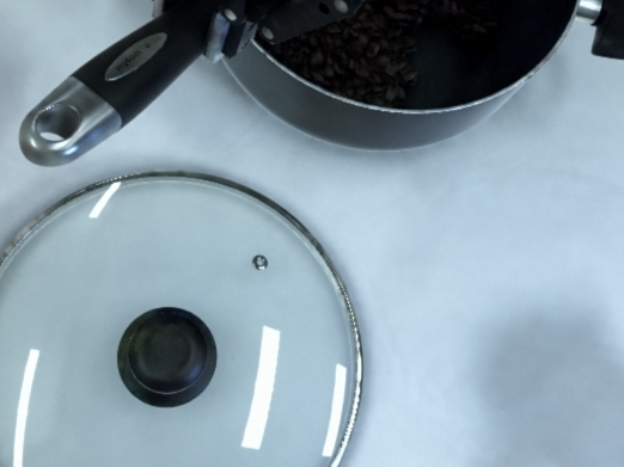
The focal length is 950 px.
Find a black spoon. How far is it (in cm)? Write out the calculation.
Pixel: (124, 62)
Edges: (107, 47), (150, 105)
Size in the image = √((150 − 107)² + (105 − 47)²) = 72 px
Actual size ≈ 2.9 cm
Depth = focal length × actual size / size in the image = 950 × 2.9 / 72 = 38.3 cm
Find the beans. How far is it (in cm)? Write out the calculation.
Pixel: (395, 43)
Edges: (381, 15), (384, 80)
Size in the image = √((384 − 381)² + (80 − 15)²) = 65 px
Actual size ≈ 4.8 cm
Depth = focal length × actual size / size in the image = 950 × 4.8 / 65 = 70.2 cm
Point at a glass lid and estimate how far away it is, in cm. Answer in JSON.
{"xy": [95, 389], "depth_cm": 56.0}
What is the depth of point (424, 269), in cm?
63.6
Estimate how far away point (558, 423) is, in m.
0.61
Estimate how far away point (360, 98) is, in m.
0.65
